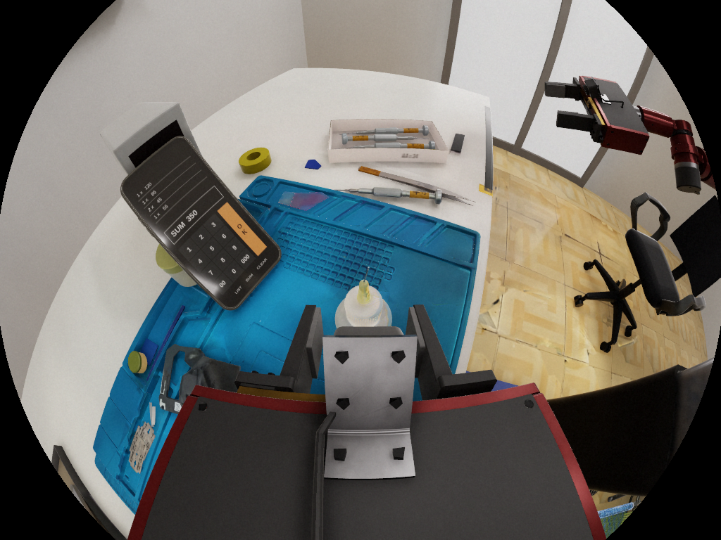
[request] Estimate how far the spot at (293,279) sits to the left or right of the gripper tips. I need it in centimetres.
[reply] 6.6 centimetres to the left.
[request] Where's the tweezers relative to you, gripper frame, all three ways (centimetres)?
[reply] 11.1 centimetres to the right / 5.8 centimetres up / 16.7 centimetres forward.
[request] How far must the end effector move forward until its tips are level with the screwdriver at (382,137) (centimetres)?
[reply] About 26.7 centimetres.
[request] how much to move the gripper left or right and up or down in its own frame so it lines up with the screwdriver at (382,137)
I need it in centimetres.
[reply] 3.1 centimetres to the right / 12.8 centimetres up.
